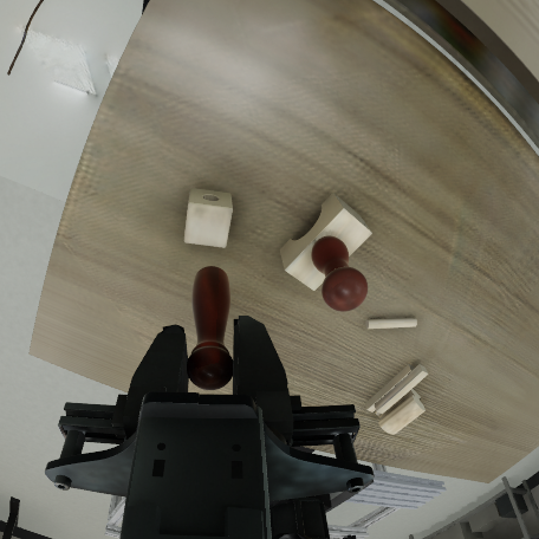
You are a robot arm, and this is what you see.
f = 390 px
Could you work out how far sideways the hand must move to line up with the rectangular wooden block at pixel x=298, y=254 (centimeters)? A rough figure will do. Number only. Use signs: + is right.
+6
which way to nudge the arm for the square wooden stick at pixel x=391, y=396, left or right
right
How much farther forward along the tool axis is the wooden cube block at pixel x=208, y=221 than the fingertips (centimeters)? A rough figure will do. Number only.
11
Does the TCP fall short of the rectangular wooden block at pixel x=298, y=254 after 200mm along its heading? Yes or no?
No
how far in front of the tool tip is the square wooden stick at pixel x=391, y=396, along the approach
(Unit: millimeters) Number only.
125
